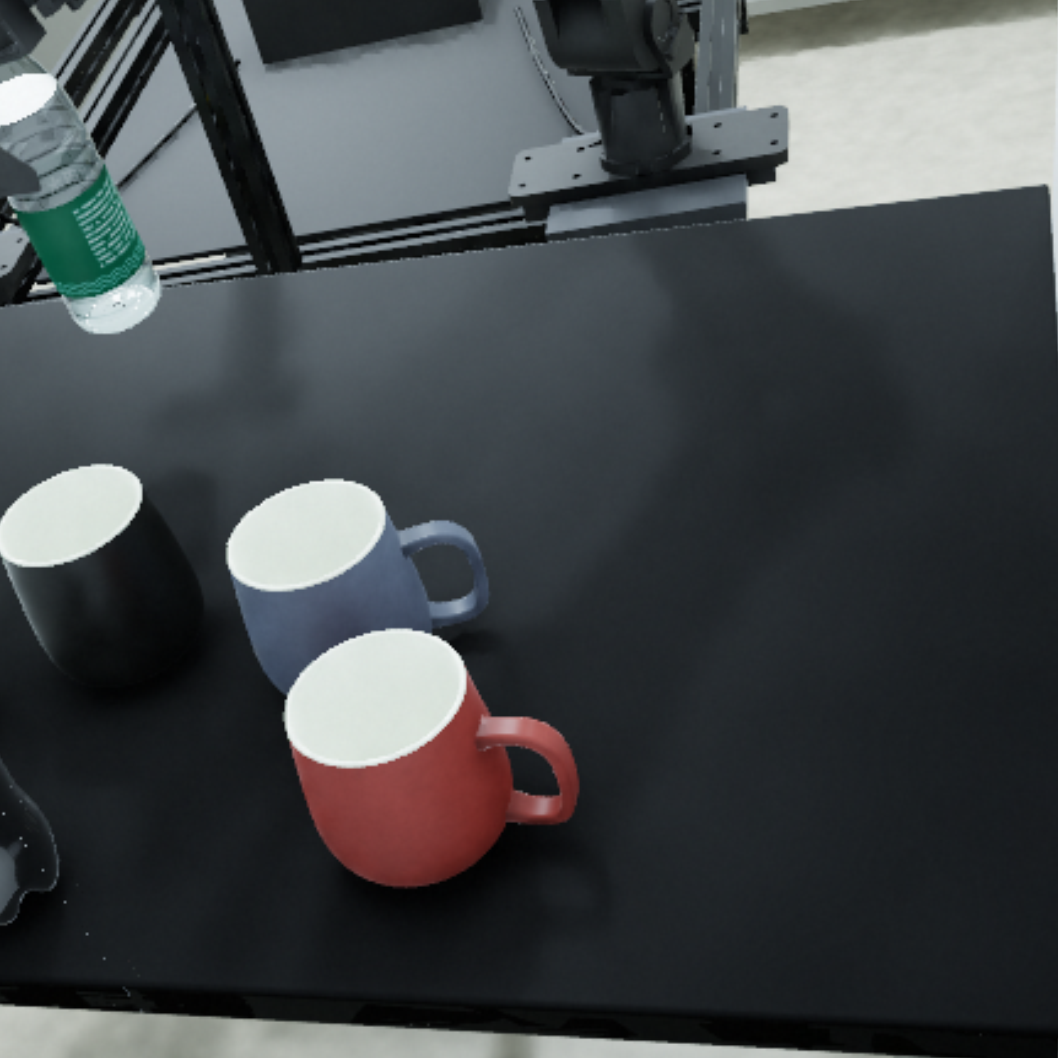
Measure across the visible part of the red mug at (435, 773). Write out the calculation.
Physical span ~ 11.3 cm
Opposite edges: (365, 633), (478, 859)
Span in pixels = sqrt((478 - 365)**2 + (859 - 633)**2) = 253 px
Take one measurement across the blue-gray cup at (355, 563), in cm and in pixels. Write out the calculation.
Physical span ~ 11.5 cm
Opposite edges: (241, 611), (455, 522)
Span in pixels = sqrt((455 - 241)**2 + (611 - 522)**2) = 232 px
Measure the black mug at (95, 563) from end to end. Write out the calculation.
Physical span ~ 12.2 cm
Opposite edges: (52, 476), (152, 676)
Span in pixels = sqrt((152 - 52)**2 + (676 - 476)**2) = 224 px
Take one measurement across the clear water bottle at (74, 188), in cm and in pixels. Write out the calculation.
Physical span ~ 5.7 cm
Opposite edges: (17, 217), (107, 172)
Span in pixels = sqrt((107 - 17)**2 + (217 - 172)**2) = 101 px
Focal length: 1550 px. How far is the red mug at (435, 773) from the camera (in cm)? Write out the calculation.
Depth = focal length * physical span / span in pixels = 1550 * 11.3 / 253 = 69.2 cm
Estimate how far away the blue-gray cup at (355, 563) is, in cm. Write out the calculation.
Depth = focal length * physical span / span in pixels = 1550 * 11.5 / 232 = 76.8 cm
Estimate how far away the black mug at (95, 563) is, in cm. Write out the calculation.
Depth = focal length * physical span / span in pixels = 1550 * 12.2 / 224 = 84.4 cm
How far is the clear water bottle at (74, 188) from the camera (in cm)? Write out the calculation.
Depth = focal length * physical span / span in pixels = 1550 * 5.7 / 101 = 87.5 cm
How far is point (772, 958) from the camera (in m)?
0.634
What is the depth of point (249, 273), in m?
1.293
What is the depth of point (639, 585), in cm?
80.6
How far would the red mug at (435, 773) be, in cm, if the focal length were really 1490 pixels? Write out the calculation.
Depth = focal length * physical span / span in pixels = 1490 * 11.3 / 253 = 66.5 cm
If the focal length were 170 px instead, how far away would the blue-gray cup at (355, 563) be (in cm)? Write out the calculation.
Depth = focal length * physical span / span in pixels = 170 * 11.5 / 232 = 8.4 cm
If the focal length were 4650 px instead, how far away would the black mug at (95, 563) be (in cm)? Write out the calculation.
Depth = focal length * physical span / span in pixels = 4650 * 12.2 / 224 = 253.3 cm
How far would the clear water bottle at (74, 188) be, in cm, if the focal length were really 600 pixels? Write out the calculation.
Depth = focal length * physical span / span in pixels = 600 * 5.7 / 101 = 33.9 cm
